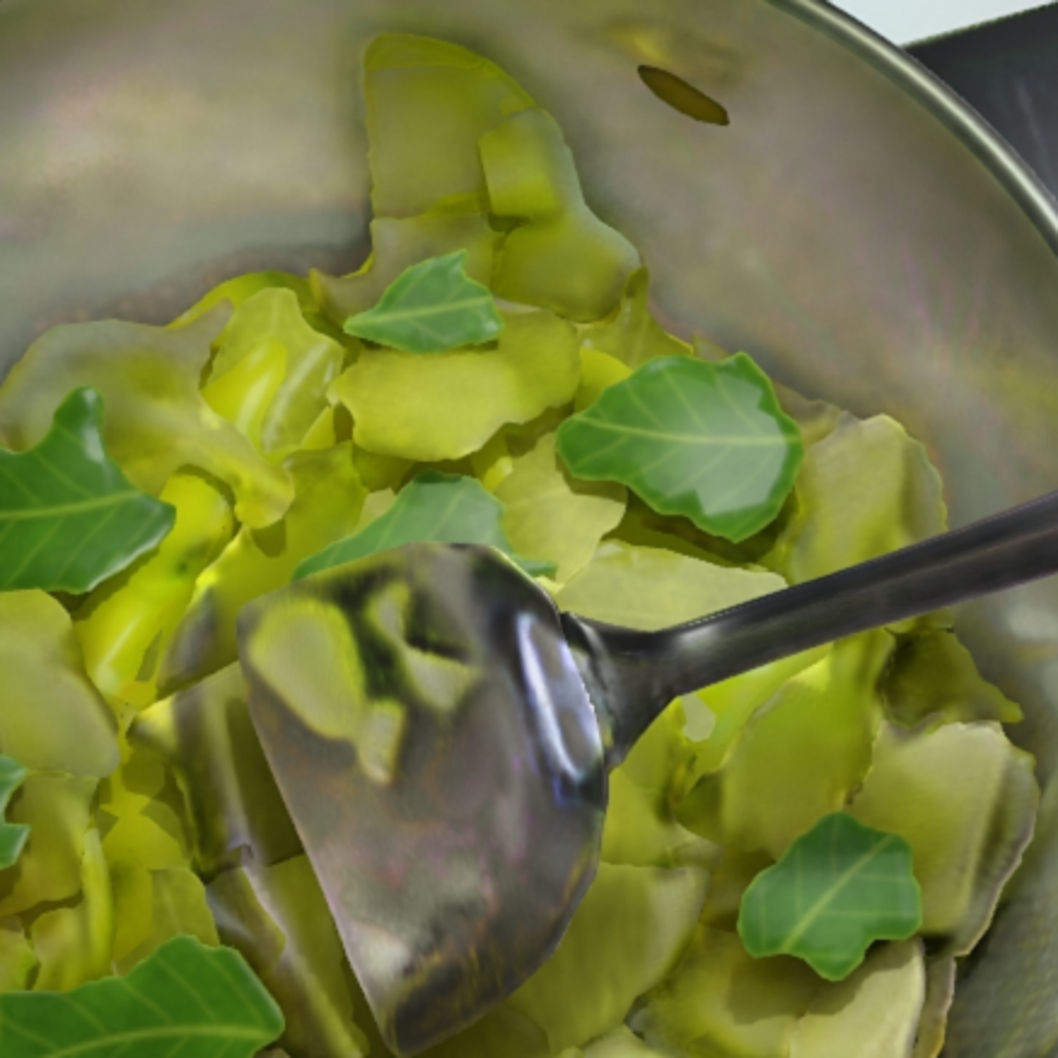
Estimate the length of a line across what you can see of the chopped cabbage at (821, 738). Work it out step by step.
Actual size ~ 6.5 cm
Endpoints: (679, 821), (970, 652)
Size in pixels = sqrt((970 - 679)**2 + (821 - 652)**2) = 337 px
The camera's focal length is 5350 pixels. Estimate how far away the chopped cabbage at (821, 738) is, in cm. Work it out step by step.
Distance = focal length * actual size / size in pixels = 5350 * 6.5 / 337 = 103.2 cm
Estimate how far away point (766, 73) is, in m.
1.002
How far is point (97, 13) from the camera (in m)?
1.012
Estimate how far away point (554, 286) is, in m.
1.040
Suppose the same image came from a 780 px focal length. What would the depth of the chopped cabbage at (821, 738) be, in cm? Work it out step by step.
Distance = focal length * actual size / size in pixels = 780 * 6.5 / 337 = 15.0 cm
